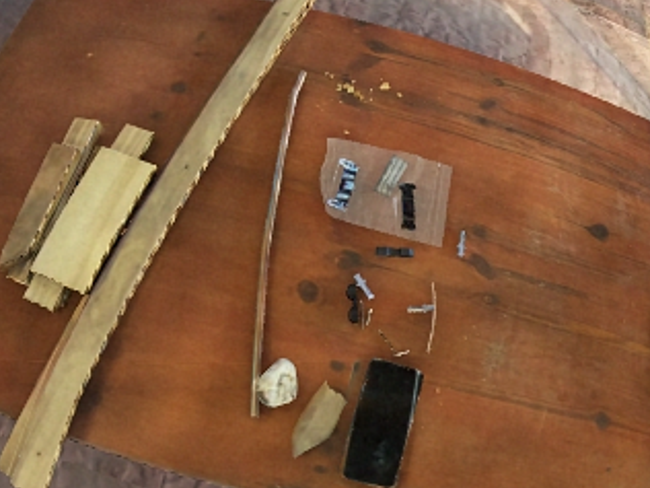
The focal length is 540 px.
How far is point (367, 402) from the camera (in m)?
0.650
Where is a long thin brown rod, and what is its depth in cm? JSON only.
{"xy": [262, 272], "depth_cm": 67.5}
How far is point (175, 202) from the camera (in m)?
0.672
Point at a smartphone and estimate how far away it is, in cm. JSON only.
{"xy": [375, 447], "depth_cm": 63.8}
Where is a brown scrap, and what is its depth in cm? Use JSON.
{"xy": [321, 419], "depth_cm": 64.3}
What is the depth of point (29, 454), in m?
0.575
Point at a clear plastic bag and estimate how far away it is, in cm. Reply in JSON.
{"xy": [371, 208], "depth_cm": 71.9}
